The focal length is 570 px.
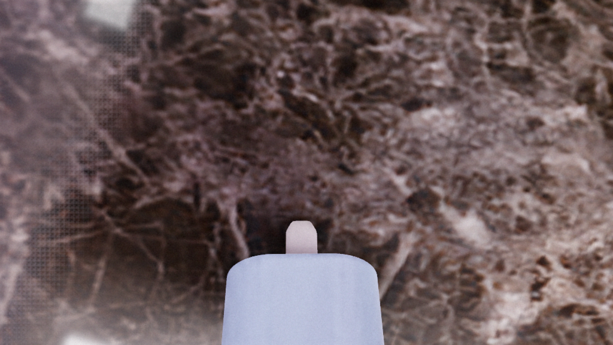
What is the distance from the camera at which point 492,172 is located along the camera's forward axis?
5.47 inches

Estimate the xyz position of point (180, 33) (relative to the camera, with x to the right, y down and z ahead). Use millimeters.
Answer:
(-29, -32, 130)

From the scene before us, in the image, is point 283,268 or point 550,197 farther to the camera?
point 550,197

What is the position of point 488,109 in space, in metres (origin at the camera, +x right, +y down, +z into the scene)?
(0.043, -0.015, 0.137)

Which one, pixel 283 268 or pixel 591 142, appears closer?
pixel 283 268

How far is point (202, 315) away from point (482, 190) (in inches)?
2.95

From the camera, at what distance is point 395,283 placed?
0.141 meters

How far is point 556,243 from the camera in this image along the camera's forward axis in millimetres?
142

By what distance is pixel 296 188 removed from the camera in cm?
13.7

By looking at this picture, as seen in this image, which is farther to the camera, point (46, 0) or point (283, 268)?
point (46, 0)

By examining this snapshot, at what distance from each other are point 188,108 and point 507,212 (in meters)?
0.081

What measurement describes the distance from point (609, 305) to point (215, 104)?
0.110 m

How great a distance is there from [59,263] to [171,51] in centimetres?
5.7

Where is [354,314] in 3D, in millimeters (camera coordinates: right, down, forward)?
(8, 22, 91)

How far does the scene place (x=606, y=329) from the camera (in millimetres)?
146

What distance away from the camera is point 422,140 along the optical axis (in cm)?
13.7

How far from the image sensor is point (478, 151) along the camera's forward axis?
138mm

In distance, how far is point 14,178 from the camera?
0.436 feet

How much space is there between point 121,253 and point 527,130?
10.2 cm

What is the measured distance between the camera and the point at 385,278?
141 millimetres

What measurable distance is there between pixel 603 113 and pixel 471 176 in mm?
35
